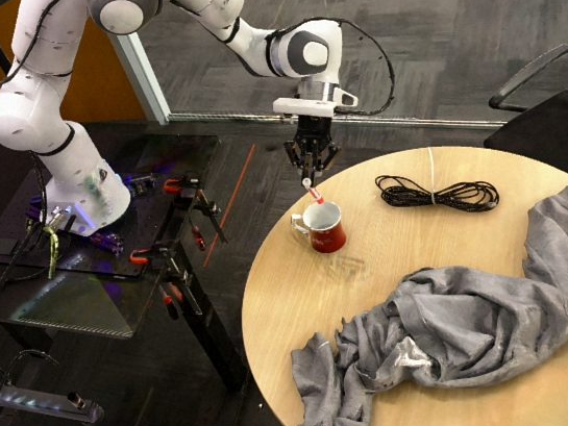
The camera sees the red cup near column 318, row 224 at a depth of 1.62 m.
The camera sees the surface at column 537, row 280 at a depth of 1.39 m.
The camera sees the grey sweatshirt near column 430, row 306 at a depth of 1.33 m.
